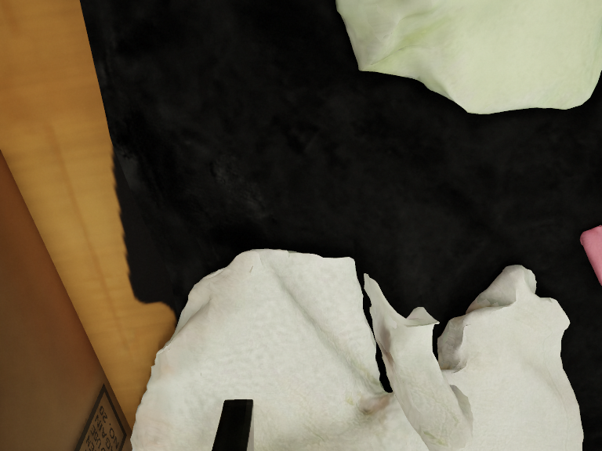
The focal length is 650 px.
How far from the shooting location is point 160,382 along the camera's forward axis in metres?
0.35

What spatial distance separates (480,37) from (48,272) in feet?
0.80

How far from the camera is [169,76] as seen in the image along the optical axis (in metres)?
0.31

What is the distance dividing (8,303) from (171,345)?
87mm

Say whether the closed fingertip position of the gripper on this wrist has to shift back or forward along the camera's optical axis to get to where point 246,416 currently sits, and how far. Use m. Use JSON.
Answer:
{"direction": "back", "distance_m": 0.026}

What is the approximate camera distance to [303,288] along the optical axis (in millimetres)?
338

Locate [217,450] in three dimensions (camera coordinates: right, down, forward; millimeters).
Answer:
(-16, 43, 125)

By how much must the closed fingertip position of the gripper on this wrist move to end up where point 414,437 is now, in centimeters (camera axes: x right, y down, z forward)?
(2.6, 6.3, 17.1)

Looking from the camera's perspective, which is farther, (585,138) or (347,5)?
(585,138)

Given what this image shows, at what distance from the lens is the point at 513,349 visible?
0.33 metres

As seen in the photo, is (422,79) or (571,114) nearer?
(422,79)

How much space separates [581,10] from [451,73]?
0.06m

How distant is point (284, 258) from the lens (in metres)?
0.33

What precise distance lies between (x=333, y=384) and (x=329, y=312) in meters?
0.04

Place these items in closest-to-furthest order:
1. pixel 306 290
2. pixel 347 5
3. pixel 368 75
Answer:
pixel 347 5, pixel 368 75, pixel 306 290

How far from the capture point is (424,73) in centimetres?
29.6

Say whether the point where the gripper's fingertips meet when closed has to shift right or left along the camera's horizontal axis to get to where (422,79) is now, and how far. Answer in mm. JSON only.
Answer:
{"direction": "right", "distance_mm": 24}

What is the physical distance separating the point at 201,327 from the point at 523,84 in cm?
19.4

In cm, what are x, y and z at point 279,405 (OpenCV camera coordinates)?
(-1.1, 9.6, 34.5)

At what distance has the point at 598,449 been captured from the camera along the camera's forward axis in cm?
39.2

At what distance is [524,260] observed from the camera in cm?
35.0

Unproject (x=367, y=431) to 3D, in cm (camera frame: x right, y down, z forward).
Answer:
(3.4, 10.7, 33.6)

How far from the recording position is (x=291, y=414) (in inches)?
13.61

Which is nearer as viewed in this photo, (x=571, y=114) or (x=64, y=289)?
(x=571, y=114)

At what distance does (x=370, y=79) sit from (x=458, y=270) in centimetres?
11.4

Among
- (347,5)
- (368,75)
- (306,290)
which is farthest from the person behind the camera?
(306,290)

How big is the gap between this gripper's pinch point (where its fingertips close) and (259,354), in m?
0.18
